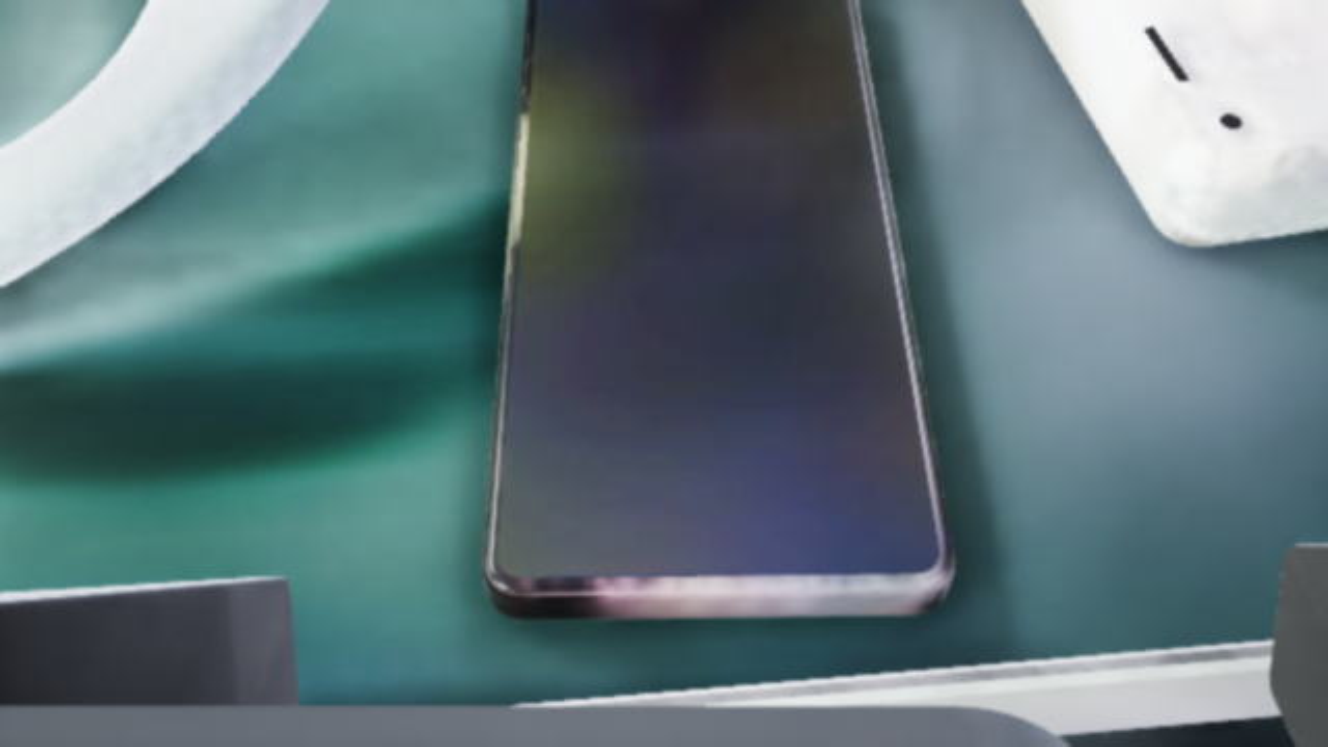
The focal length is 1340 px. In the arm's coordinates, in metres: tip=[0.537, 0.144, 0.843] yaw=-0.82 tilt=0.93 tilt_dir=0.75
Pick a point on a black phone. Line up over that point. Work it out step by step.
Black phone: at (748, 314)
Where the gripper would land: below the image
Gap right in the image ≈ 0.002 m
Gap up in the image ≈ 0.093 m
Image right, in the arm's axes = (cos(yaw), sin(yaw)) = (cos(-0.82), sin(-0.82)) = (0.682, -0.731)
Image up, in the arm's axes = (-sin(yaw), cos(yaw)) = (0.731, 0.682)
Move = gap right * image right + gap up * image up = 0.002 * (0.682, -0.731) + 0.093 * (0.731, 0.682) = (0.069, 0.062) m
Goal = tip + move = (0.537, 0.144) + (0.069, 0.062) = (0.606, 0.206) m
Length of the move = sqrt(0.069^2 + 0.062^2) = 0.093 m
Lined up already (within 0.02 m)? 0.093 >= 0.02, so no
